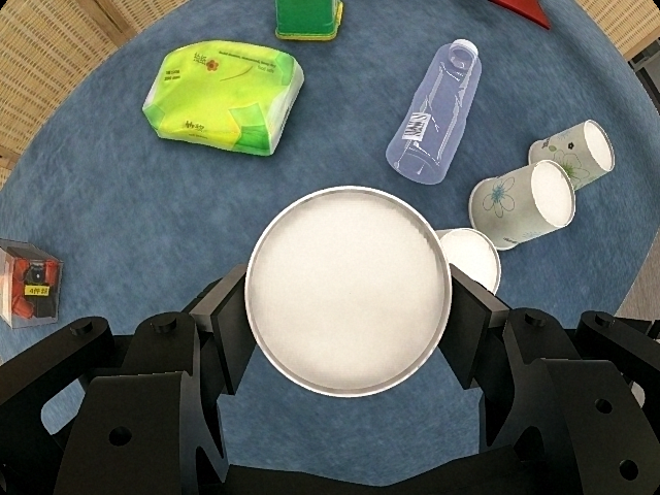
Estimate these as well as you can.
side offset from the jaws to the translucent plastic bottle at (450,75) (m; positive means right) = 0.103
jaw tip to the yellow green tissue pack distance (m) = 0.209
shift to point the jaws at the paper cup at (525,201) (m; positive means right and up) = (0.139, 0.026)
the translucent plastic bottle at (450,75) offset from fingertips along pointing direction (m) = 0.156
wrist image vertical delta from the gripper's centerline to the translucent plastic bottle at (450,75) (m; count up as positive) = 0.134
